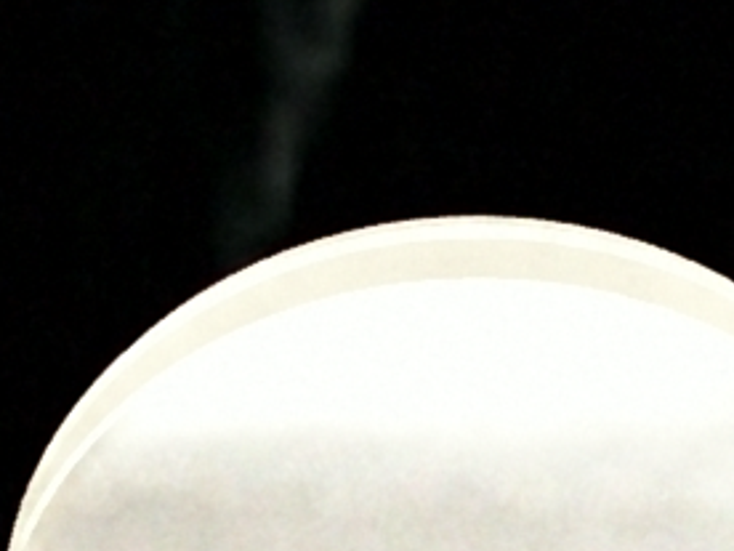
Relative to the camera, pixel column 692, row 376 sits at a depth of 14 centimeters.
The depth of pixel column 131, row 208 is 15 centimeters.
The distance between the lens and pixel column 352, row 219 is 15 centimeters.
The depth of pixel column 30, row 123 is 14 centimeters.
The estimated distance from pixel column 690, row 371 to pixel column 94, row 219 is 5 centimeters.
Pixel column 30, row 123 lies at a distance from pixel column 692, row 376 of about 5 centimeters.
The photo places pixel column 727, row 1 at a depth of 14 centimeters.
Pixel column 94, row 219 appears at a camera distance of 15 centimeters.
